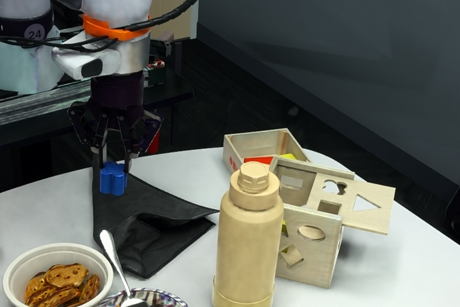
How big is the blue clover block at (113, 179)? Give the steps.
True span ≈ 4.9 cm
Endpoints: (113, 162), (113, 194)
Span in the image = 194 − 162 = 32 px
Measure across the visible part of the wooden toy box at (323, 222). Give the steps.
True span ≈ 19.5 cm
Endpoints: (310, 284), (335, 168)
Span in the image = √((335 − 310)² + (284 − 168)²) = 119 px
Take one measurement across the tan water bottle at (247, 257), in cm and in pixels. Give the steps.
True span ≈ 8.8 cm
Endpoints: (216, 254), (277, 260)
Span in the image = √((277 − 216)² + (260 − 254)²) = 61 px
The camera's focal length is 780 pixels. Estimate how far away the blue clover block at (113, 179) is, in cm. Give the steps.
Distance from the camera = focal length × true span ÷ span in the image = 780 × 4.9 ÷ 32 = 119.4 cm
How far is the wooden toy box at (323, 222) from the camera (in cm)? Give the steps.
Distance from the camera = focal length × true span ÷ span in the image = 780 × 19.5 ÷ 119 = 127.8 cm
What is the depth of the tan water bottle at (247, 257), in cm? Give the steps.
Distance from the camera = focal length × true span ÷ span in the image = 780 × 8.8 ÷ 61 = 112.5 cm
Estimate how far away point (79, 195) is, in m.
1.39
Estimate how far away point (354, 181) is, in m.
1.28
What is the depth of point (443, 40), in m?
2.58
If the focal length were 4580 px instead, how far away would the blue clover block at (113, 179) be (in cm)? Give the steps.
Distance from the camera = focal length × true span ÷ span in the image = 4580 × 4.9 ÷ 32 = 701.3 cm
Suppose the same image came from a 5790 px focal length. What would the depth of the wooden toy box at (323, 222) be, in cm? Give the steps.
Distance from the camera = focal length × true span ÷ span in the image = 5790 × 19.5 ÷ 119 = 948.8 cm
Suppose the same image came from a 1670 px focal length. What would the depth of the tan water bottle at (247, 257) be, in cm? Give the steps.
Distance from the camera = focal length × true span ÷ span in the image = 1670 × 8.8 ÷ 61 = 240.9 cm
